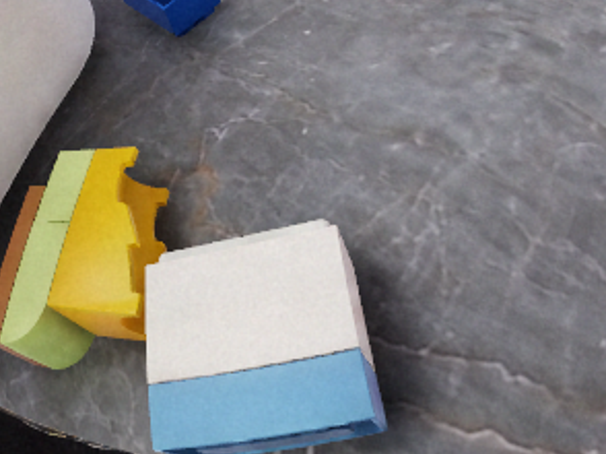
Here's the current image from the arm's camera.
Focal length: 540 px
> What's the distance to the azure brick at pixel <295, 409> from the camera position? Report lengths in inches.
5.4 inches.
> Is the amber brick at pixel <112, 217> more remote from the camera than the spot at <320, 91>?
No.
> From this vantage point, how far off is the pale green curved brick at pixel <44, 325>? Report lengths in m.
0.174 meters.
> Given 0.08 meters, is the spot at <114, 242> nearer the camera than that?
No.
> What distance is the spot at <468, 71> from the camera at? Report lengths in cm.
21.8 centimeters.
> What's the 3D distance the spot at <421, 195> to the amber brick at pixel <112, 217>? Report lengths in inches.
4.4 inches.
